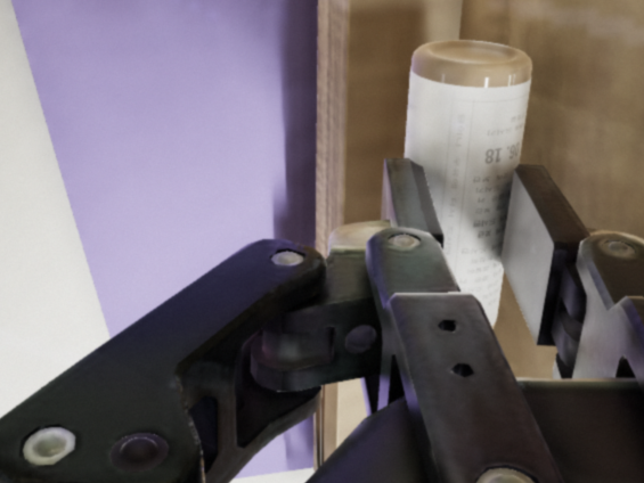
Question: Can you tell how far point (477, 272) is from the camera?
Options: 1.7 in | 2.7 in | 6.6 in | 4.2 in
Answer: 6.6 in

Question: Find the difference in distance from the camera, point (151, 65) versus point (541, 76).
Options: 3.5 in | 1.9 in
Answer: 1.9 in

Question: For the log: distance between point (477, 272) and point (170, 133)?
Options: 4.4 in | 6.3 in | 3.0 in
Answer: 4.4 in

Question: How far off is point (164, 139) from whoever took this picture?
Options: 15.5 in | 9.3 in
Answer: 9.3 in

Question: In the actual world, point (27, 239) is how far from point (151, 65)?
Options: 4.6 in | 1.7 in | 7.5 in | 2.8 in
Answer: 2.8 in

Question: For this image, is point (152, 106) less than 5 in away from the camera?
Options: Yes | No
Answer: No

Question: quick q: point (27, 239) under 20 in from the cam?
Options: No | Yes
Answer: Yes

